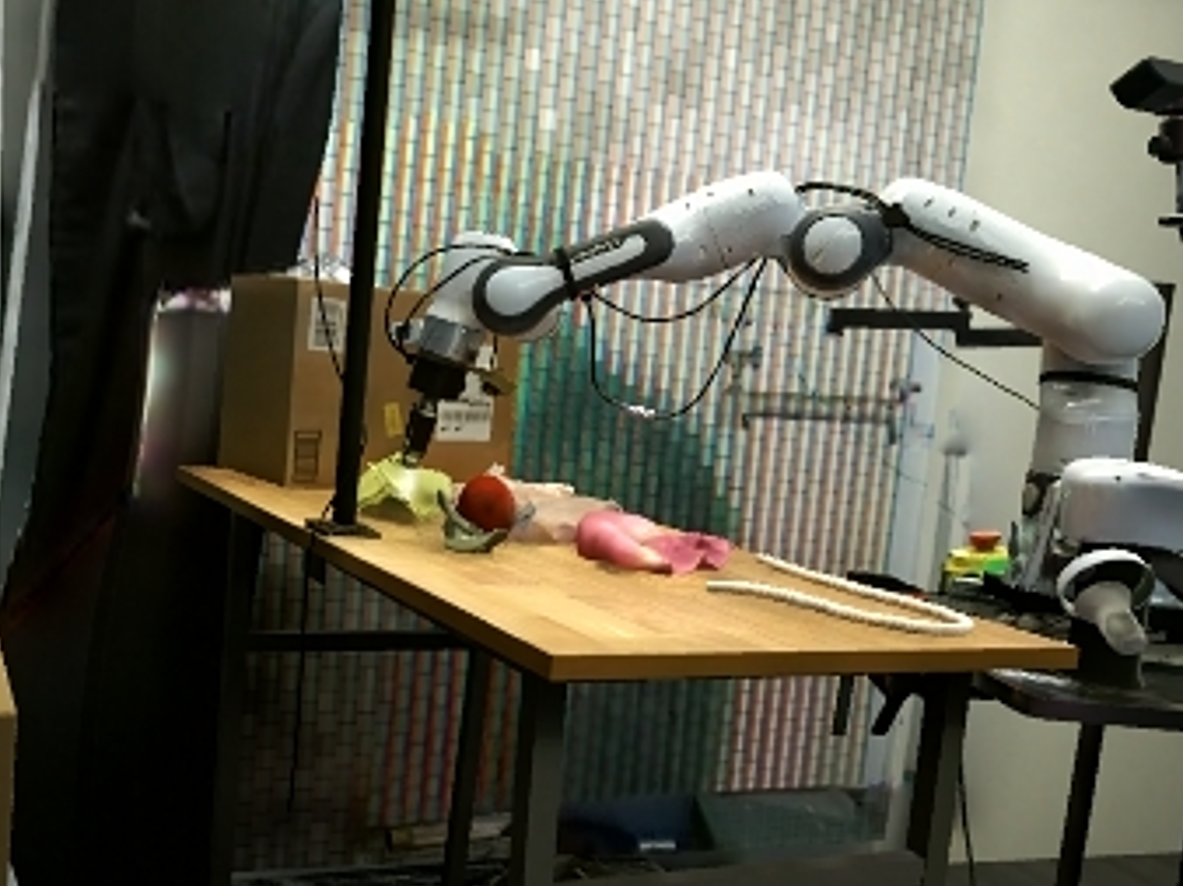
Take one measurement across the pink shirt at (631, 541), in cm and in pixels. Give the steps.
Actual span ≈ 18.1 cm
Opposite edges: (578, 530), (727, 562)
Apparent span = √((727 - 578)² + (562 - 530)²) = 152 px
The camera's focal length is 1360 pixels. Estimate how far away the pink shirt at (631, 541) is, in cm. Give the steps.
Depth = focal length × actual span / apparent span = 1360 × 18.1 / 152 = 161.9 cm
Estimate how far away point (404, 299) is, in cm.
206.0
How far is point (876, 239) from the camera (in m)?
1.630
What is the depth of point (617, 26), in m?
2.665
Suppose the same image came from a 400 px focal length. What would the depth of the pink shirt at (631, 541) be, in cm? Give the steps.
Depth = focal length × actual span / apparent span = 400 × 18.1 / 152 = 47.6 cm
